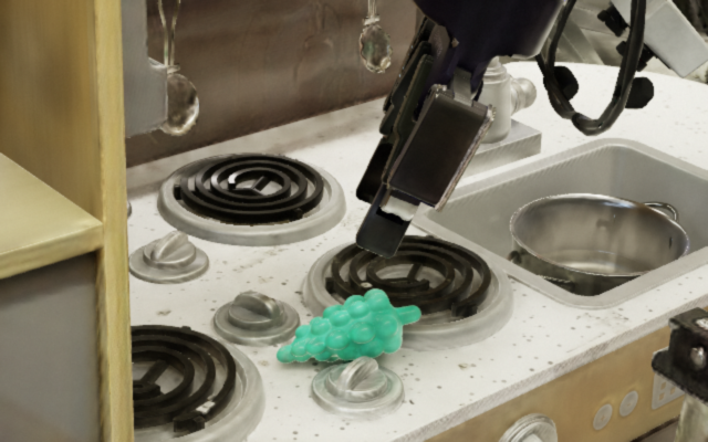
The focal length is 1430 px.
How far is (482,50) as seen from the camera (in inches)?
27.61

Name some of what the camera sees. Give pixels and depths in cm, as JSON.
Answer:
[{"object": "tap lever", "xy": [521, 86], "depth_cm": 113.4}, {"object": "hob knob", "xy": [260, 314], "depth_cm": 87.2}, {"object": "round hanging utensil", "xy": [178, 123], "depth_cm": 101.6}]

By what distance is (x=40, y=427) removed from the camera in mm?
621

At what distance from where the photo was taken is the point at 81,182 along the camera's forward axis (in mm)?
599

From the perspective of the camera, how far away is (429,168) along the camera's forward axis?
0.70 meters

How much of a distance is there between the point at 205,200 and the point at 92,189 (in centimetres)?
41.7

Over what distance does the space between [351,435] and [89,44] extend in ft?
1.00

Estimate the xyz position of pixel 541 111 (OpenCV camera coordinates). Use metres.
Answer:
(0.160, -0.094, 1.225)

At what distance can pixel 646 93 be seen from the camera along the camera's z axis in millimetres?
754

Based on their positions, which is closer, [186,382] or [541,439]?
[186,382]

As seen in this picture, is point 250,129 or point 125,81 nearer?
point 125,81

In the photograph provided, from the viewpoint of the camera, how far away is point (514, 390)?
2.762 feet

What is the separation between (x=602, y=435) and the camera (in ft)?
3.06

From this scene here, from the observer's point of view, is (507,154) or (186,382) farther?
(507,154)

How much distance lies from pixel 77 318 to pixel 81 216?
4.6 cm

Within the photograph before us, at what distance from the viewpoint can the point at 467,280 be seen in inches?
35.79

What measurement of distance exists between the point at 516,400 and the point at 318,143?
0.36 metres

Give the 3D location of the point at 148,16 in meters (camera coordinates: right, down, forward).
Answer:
(-0.149, -0.149, 1.044)
